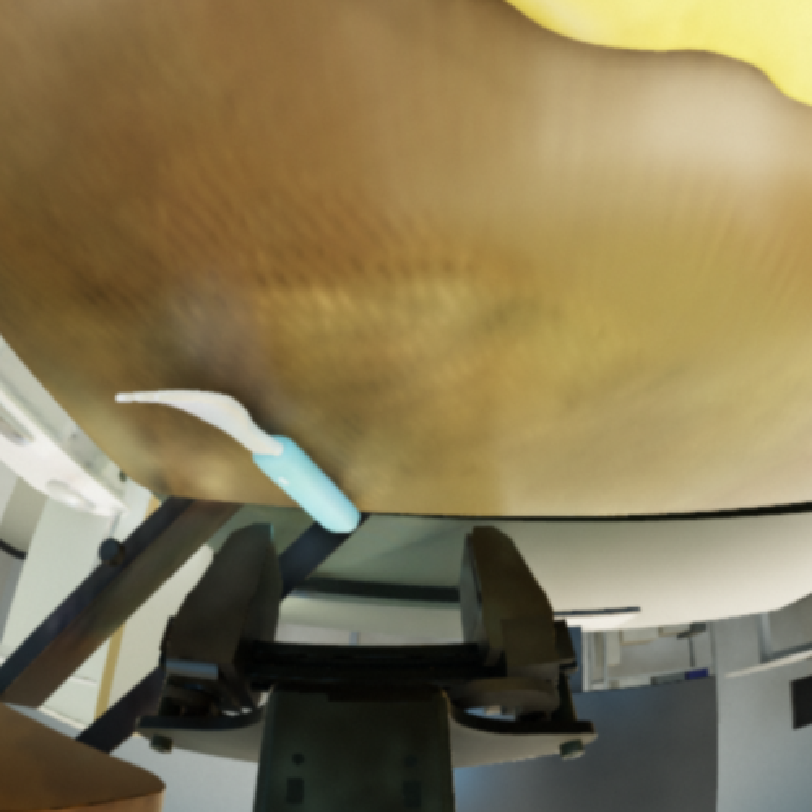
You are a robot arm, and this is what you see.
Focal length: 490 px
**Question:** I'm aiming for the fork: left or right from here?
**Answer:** Left.

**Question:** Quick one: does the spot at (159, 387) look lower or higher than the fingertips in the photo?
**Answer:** Higher.

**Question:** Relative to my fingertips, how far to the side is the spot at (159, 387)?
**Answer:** 58 millimeters left.

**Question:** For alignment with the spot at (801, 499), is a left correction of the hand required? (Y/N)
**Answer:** N.

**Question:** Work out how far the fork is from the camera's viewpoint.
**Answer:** Around 153 millimeters.

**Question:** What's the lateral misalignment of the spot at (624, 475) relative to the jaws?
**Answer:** 83 millimeters right.

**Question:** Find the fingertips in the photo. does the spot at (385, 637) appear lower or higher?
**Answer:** Lower.

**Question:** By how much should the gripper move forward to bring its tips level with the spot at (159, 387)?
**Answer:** Around 15 millimeters.

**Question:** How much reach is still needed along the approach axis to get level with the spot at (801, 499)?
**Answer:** Around 12 millimeters.

